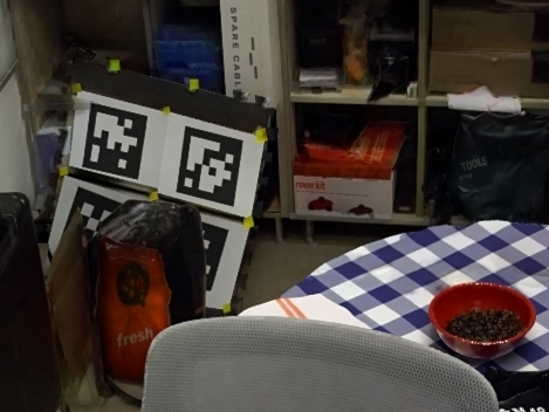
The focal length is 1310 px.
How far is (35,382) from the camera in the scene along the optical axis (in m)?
2.819

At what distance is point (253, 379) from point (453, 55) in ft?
6.315

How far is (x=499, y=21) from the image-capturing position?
129.17 inches

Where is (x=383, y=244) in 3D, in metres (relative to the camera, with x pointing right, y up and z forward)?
(0.192, -0.067, 2.320)

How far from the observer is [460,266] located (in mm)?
2255

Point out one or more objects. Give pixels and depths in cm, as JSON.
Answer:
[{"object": "red bowl", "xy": [448, 302], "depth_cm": 210.2}, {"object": "bag", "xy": [165, 239], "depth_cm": 303.2}]

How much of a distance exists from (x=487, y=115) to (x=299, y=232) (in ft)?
2.196

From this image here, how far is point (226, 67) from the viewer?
3292 mm

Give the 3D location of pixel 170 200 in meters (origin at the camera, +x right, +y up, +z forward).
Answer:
(-0.272, 0.014, 3.410)

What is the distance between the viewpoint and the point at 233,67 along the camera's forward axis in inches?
129.46

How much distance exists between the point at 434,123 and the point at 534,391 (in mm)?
1927

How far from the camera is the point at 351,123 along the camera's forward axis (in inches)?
139.16

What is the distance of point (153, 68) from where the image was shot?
3423 mm

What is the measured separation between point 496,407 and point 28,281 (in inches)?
59.36

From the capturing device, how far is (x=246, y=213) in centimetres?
330.7
